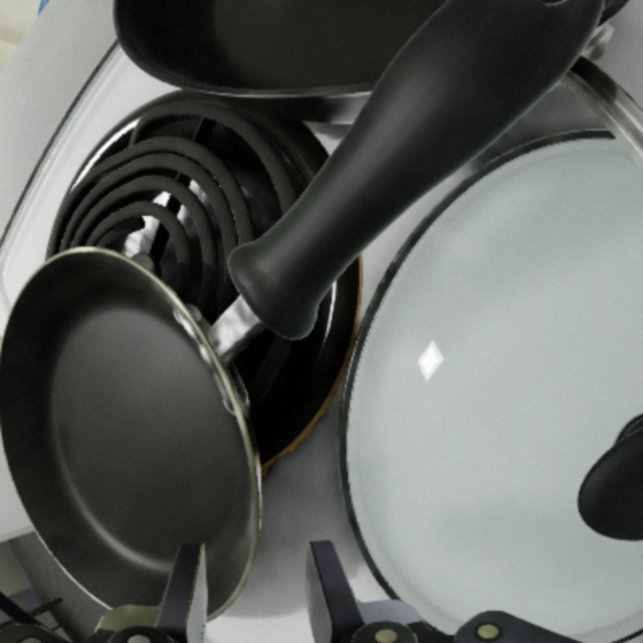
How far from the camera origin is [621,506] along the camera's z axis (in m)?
0.07

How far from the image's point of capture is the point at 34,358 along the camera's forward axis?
199mm

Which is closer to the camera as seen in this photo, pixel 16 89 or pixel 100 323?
pixel 100 323

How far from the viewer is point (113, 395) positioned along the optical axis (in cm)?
18.8

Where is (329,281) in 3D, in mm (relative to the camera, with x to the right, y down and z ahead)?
(2, -11, 103)

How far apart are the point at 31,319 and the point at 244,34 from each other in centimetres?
20.9

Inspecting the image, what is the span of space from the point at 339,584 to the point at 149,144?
22.1 centimetres

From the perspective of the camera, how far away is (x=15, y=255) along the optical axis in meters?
0.26

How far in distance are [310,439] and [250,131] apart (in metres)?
0.14

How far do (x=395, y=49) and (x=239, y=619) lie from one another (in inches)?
12.08

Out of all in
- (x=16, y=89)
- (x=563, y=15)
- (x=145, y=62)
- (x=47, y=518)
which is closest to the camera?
(x=563, y=15)

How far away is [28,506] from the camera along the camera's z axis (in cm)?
18.2

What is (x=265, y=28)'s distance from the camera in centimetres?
15.8

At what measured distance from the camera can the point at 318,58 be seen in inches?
5.85

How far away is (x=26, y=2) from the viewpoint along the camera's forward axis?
488 millimetres

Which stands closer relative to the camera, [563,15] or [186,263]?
[563,15]

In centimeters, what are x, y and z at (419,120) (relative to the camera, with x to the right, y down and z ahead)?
(2.3, -4.2, 7.3)

